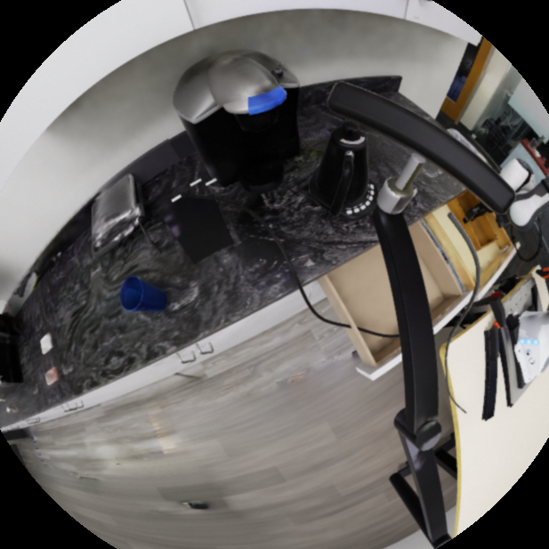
**Quick one: how much further out is the blue cup at (134, 297) than the point at (414, 473)? Use a full sentence.**
The additional distance from the camera to the blue cup at (134, 297), beyond the point at (414, 473), is 31.9 centimeters.

**Report the depth value at the black gooseneck kettle at (346, 167). Use a full sentence.**
By my estimate, the black gooseneck kettle at (346, 167) is 36.4 centimeters from the camera.

**Determine the distance from the black gooseneck kettle at (346, 167) to the point at (286, 448). Use a full sentence.**
A string stretched from the black gooseneck kettle at (346, 167) to the point at (286, 448) would measure 157.0 centimeters.

**Depth estimate for the point at (294, 490), please. Tell me briefly.**
The point at (294, 490) is at a depth of 101.9 centimeters.

